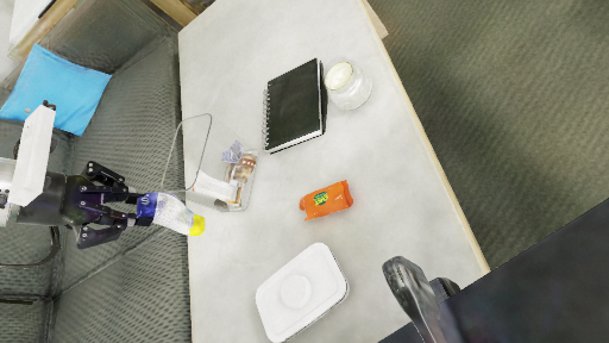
(1) Determine whether the silver candle jar at <356, 82> is narrower than 200mm. Return a boolean.
Solution: true
(2) Determine whether the orange packet at <328, 198> is narrower than 20mm. Return a boolean.
Solution: false
(3) Determine whether the clear container at <224, 191> is narrower than 86mm. Return a boolean.
Solution: false
(4) Depth of the black notebook at <296, 88> from the viewer? Reply in plain English.
Solution: Estimated at 899mm.
